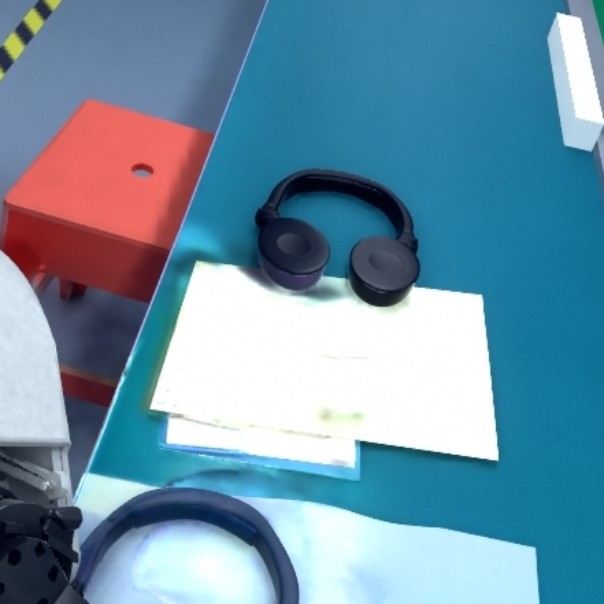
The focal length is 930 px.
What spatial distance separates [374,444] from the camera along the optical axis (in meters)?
0.756

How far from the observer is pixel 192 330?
0.805m

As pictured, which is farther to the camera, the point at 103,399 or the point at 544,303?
the point at 103,399

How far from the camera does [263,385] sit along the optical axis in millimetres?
772

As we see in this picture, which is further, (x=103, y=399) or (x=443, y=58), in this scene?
(x=103, y=399)

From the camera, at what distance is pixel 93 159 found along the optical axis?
1321mm

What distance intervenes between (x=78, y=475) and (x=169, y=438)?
822mm

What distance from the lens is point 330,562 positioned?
0.670 meters

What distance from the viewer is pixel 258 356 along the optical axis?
79.5cm

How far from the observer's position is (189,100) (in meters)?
2.312

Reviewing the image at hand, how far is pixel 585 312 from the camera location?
923 mm

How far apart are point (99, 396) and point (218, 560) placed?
2.593ft

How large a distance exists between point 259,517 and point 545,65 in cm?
89.6

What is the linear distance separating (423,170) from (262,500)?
49.5cm

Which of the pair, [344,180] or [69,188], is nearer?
[344,180]

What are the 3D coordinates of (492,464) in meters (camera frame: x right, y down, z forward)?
(0.156, 0.134, 0.762)

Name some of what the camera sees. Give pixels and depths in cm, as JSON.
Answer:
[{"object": "black headphones", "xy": [386, 271], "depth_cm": 87.2}, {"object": "paper sheet", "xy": [240, 317], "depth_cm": 82.8}, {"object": "paper slip", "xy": [347, 460], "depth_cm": 73.6}]

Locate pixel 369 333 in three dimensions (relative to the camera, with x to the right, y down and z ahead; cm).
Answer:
(6.1, 2.9, 84.2)
